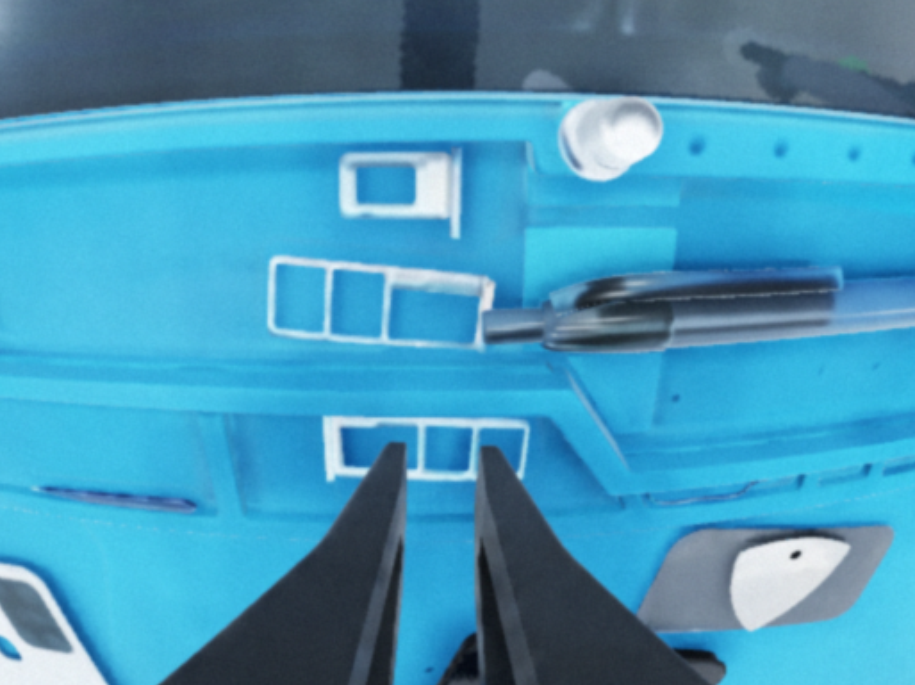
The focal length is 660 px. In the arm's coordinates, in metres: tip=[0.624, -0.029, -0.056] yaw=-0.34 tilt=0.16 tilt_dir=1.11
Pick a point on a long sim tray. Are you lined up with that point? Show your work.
Long sim tray: at (411, 277)
Spot straight below the gripper: (441, 428)
Offset right in the picture ≈ -0.005 m
Offset up in the picture ≈ 0.030 m
Picture right, in the arm's axes = (cos(yaw), sin(yaw)) = (cos(-0.34), sin(-0.34)) = (0.943, -0.333)
Picture up, in the arm's axes = (-sin(yaw), cos(yaw)) = (0.333, 0.943)
Move = offset right × picture right + offset up × picture up = -0.005 × (0.943, -0.333) + 0.030 × (0.333, 0.943) = (0.005, 0.030) m
Target = tip + move = (0.624, -0.029) + (0.005, 0.030) = (0.629, 0.001) m
Length of the move = √(0.005² + 0.030²) = 0.030 m
Lined up (within 0.02 m)? 0.030 ≥ 0.02, so no
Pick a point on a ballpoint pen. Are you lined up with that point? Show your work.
Ballpoint pen: at (723, 318)
Spot straight below the gripper: (441, 428)
Offset right in the picture ≈ 0.045 m
Offset up in the picture ≈ 0.028 m
Picture right, in the arm's axes = (cos(yaw), sin(yaw)) = (cos(-0.34), sin(-0.34)) = (0.943, -0.333)
Picture up, in the arm's axes = (-sin(yaw), cos(yaw)) = (0.333, 0.943)
Move = offset right × picture right + offset up × picture up = 0.045 × (0.943, -0.333) + 0.028 × (0.333, 0.943) = (0.052, 0.011) m
Target = tip + move = (0.624, -0.029) + (0.052, 0.011) = (0.676, -0.018) m
Length of the move = √(0.052² + 0.011²) = 0.053 m
Lined up (within 0.02 m)? 0.053 ≥ 0.02, so no
